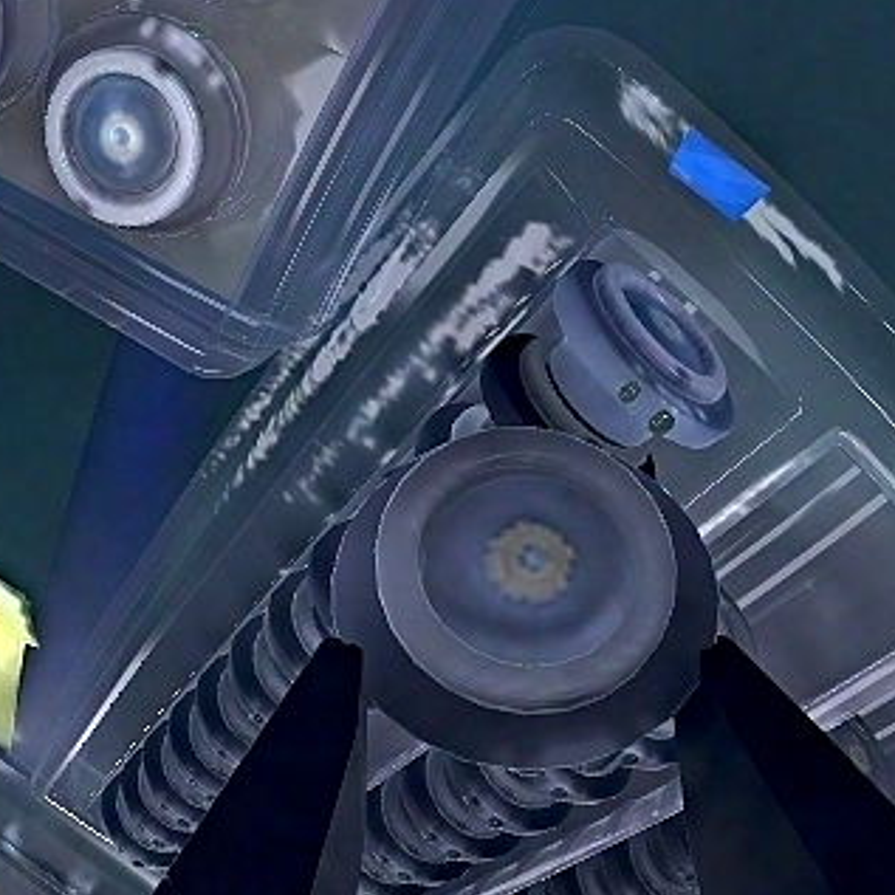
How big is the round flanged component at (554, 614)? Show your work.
True size ≈ 3.8 cm
Opposite edges: (350, 524), (699, 679)
Size in the image = √((699 − 350)² + (679 − 524)²) = 382 px
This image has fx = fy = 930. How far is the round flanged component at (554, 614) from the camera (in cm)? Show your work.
Distance from the camera = focal length × true size ÷ size in the image = 930 × 3.8 ÷ 382 = 9.3 cm
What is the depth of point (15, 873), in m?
0.337
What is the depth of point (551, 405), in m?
0.151
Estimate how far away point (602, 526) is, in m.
0.092
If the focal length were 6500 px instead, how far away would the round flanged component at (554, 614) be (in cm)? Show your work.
Distance from the camera = focal length × true size ÷ size in the image = 6500 × 3.8 ÷ 382 = 64.7 cm
